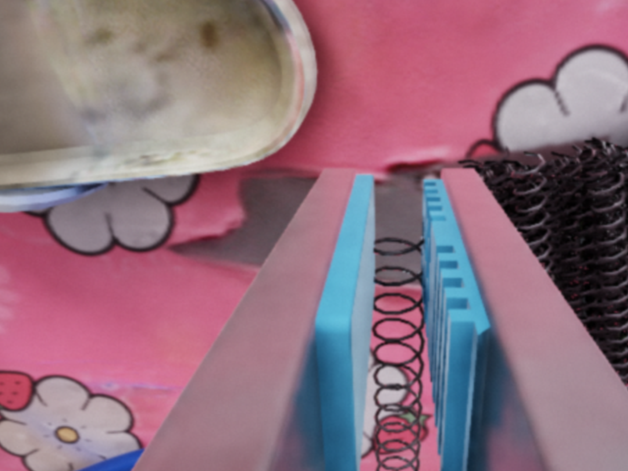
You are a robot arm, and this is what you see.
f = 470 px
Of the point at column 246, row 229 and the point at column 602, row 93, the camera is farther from the point at column 246, row 229.
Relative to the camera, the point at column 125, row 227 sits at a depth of 18.8 centimeters.
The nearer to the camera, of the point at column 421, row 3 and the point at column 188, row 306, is the point at column 421, row 3.
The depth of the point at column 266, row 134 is 14.5 centimeters.
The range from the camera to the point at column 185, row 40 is 13.9 centimeters.
